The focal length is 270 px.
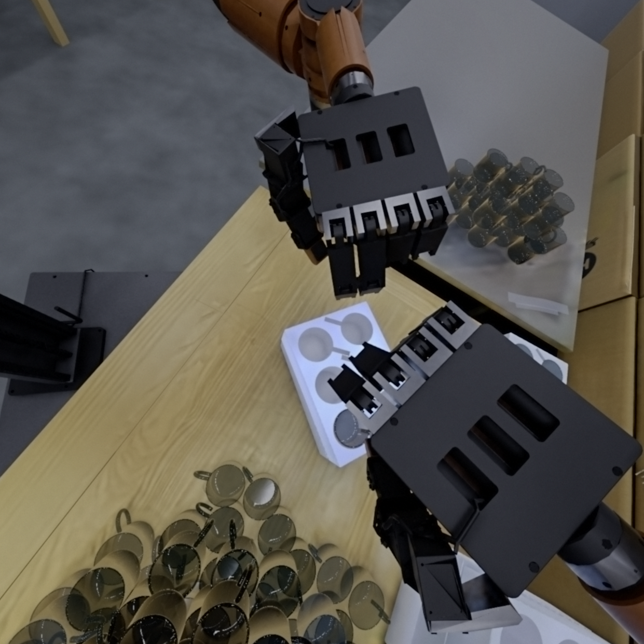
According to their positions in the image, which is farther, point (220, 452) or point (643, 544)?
point (220, 452)

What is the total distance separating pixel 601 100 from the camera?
3.395ft

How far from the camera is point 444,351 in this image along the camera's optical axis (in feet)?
0.650

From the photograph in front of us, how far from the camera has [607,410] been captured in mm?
503

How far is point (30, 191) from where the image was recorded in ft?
4.085

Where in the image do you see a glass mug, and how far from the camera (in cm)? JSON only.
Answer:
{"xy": [190, 553], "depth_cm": 35.9}

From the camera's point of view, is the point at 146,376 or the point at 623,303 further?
the point at 623,303

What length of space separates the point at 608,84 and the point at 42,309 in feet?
7.418

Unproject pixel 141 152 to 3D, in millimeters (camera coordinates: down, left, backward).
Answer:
(-897, 959, -1435)

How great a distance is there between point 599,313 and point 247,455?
818 mm

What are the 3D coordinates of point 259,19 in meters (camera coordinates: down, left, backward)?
(-0.420, 0.086, -0.374)

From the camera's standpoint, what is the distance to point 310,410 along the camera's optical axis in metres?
0.438

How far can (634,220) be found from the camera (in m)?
0.666

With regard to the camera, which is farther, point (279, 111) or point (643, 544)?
point (279, 111)

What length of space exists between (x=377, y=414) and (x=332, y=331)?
24.8cm

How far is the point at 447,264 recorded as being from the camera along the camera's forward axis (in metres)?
0.604

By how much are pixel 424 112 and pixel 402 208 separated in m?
0.101

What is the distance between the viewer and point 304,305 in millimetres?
562
